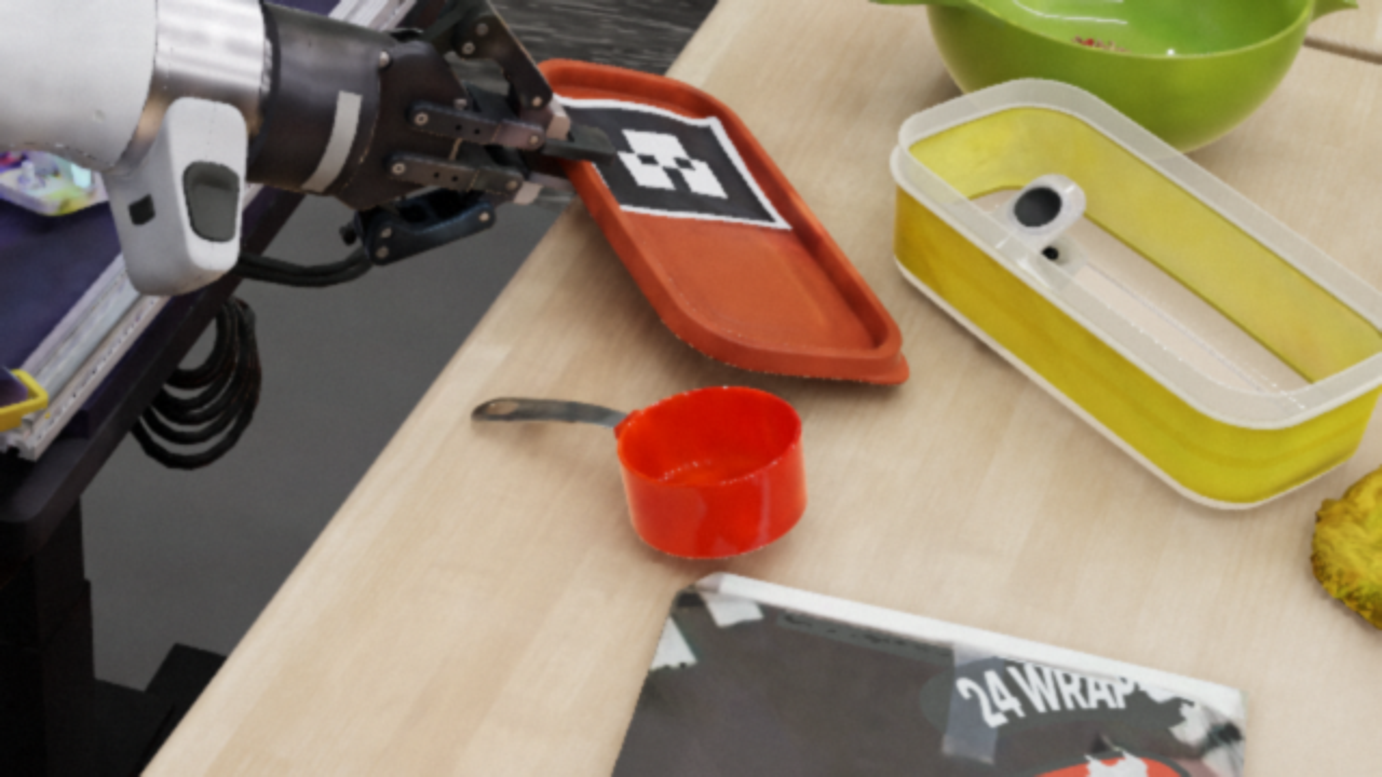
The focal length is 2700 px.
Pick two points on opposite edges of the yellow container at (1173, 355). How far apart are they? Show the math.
Real size ≈ 24.8 cm
Edges: (901, 125), (1358, 447)
Size in pixels = sqrt((1358 - 901)^2 + (447 - 125)^2) = 559 px
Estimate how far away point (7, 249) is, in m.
1.48
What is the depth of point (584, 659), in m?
1.01
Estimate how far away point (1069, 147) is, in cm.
124.9
